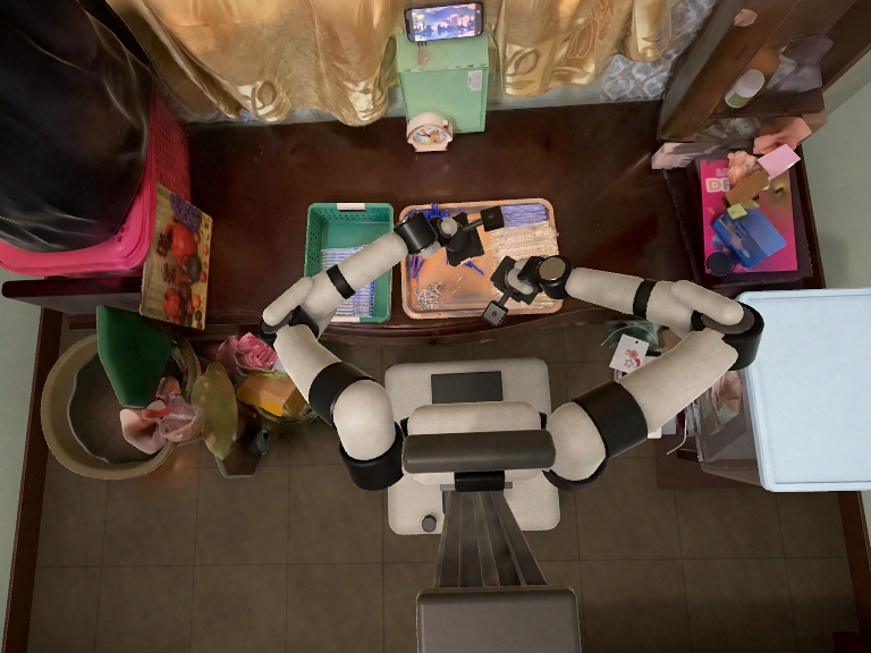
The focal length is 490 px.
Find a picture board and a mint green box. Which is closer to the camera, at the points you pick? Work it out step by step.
Picture board: at (188, 259), depth ≈ 118.9 cm
Mint green box: at (464, 59), depth ≈ 105.8 cm
Depths: 105.8 < 118.9
Closer to the camera: mint green box
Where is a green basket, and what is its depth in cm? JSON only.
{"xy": [330, 235], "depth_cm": 126.3}
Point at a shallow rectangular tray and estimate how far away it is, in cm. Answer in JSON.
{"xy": [459, 306], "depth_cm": 121.3}
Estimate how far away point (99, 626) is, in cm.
151.3
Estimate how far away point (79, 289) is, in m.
1.059
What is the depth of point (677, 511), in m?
1.479
